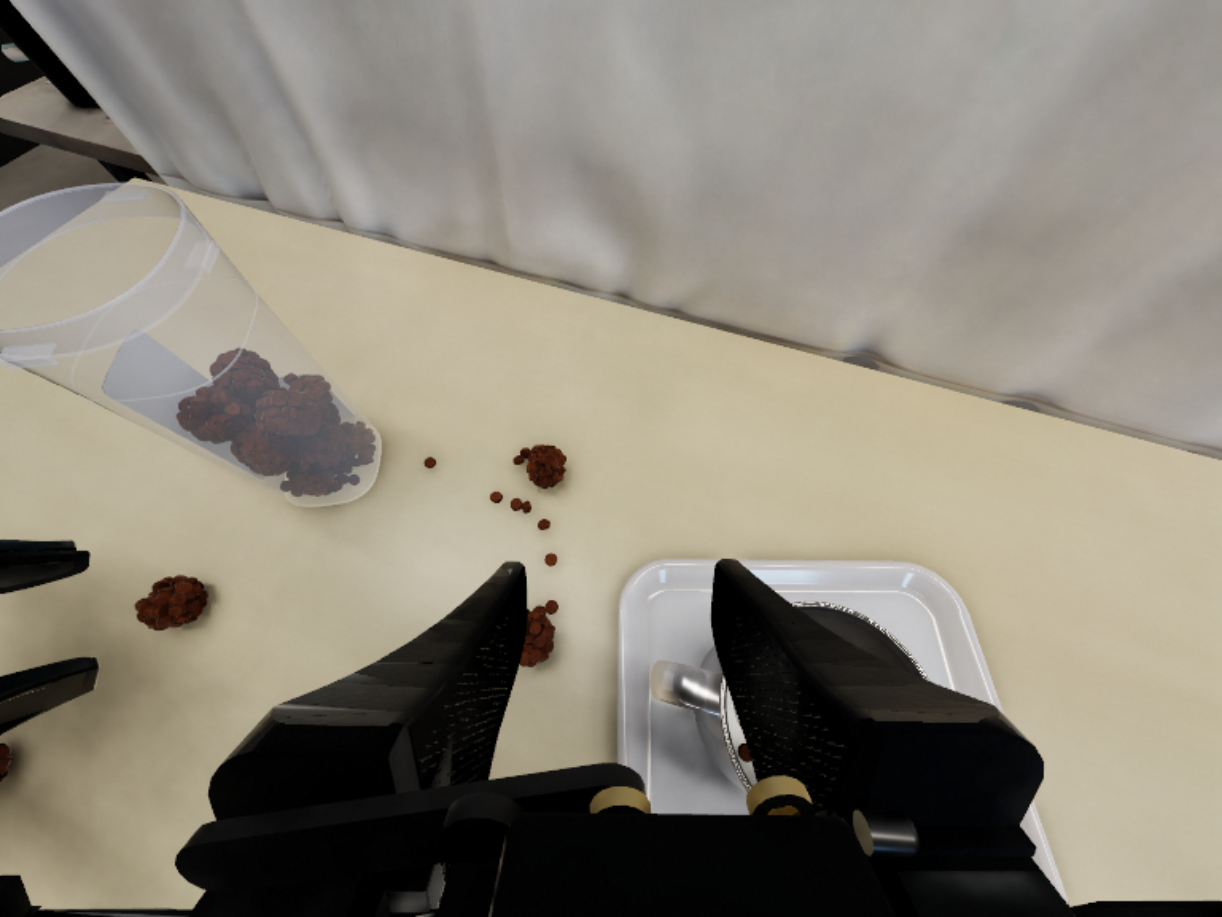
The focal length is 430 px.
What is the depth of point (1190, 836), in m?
0.208
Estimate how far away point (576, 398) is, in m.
0.327
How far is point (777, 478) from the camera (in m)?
0.296
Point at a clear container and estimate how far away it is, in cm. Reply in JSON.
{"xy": [158, 327], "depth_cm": 15.4}
